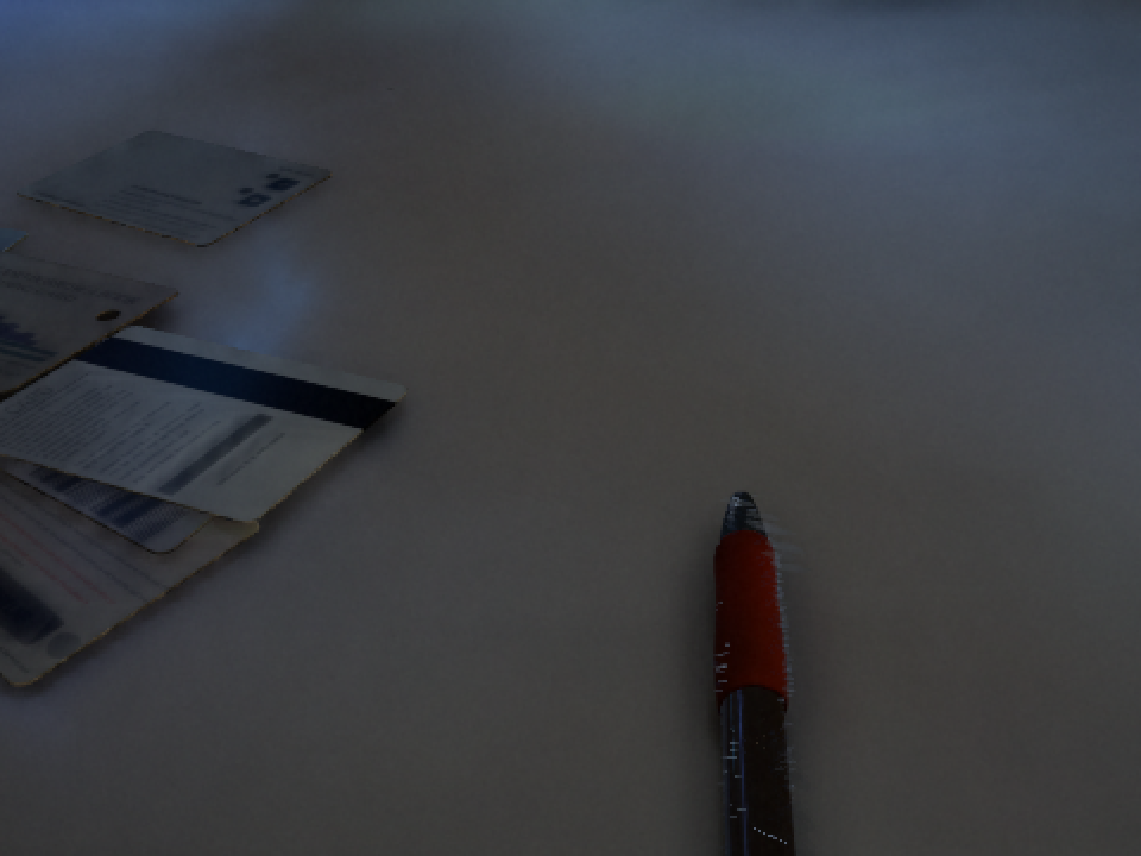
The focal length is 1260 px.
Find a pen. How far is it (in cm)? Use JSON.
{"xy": [752, 769], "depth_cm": 18.7}
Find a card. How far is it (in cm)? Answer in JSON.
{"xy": [160, 533], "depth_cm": 24.9}
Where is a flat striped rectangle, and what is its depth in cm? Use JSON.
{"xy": [188, 431], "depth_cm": 27.6}
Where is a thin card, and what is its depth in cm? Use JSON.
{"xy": [43, 571], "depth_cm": 24.4}
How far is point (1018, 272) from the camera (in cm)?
32.6
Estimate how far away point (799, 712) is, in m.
0.210
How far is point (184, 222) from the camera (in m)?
0.371
